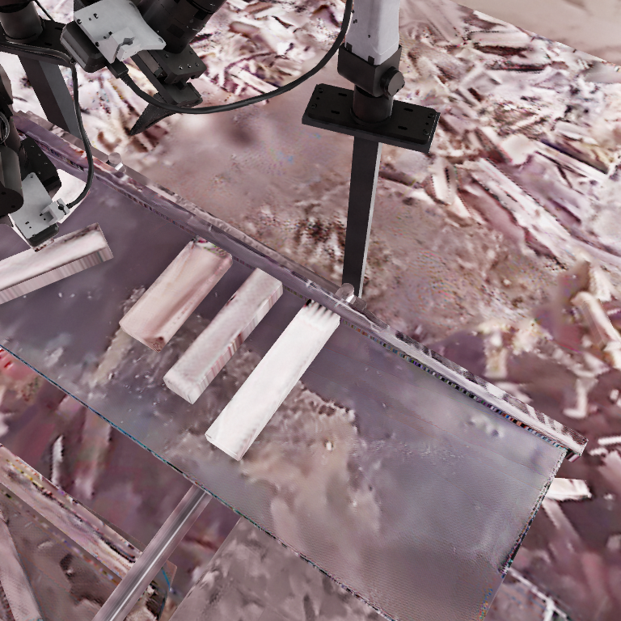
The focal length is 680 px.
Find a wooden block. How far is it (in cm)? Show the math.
Pixel: (199, 270)
Edge pixels: (137, 339), (215, 245)
Apparent size = sqrt((215 - 137)**2 + (339 - 245)**2) = 122 px
Actual size ~ 17.1 cm
Distance from the camera = focal length * actual size / apparent size = 680 * 17.1 / 122 = 95.3 cm
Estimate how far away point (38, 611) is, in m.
1.026
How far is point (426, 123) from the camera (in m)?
1.081
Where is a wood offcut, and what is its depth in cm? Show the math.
Pixel: (268, 290)
Edge pixels: (176, 392), (271, 276)
Apparent size = sqrt((271 - 176)**2 + (392 - 276)**2) = 150 px
Actual size ~ 20.2 cm
Distance from the camera = focal length * actual size / apparent size = 680 * 20.2 / 150 = 91.6 cm
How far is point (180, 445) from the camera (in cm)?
85.2
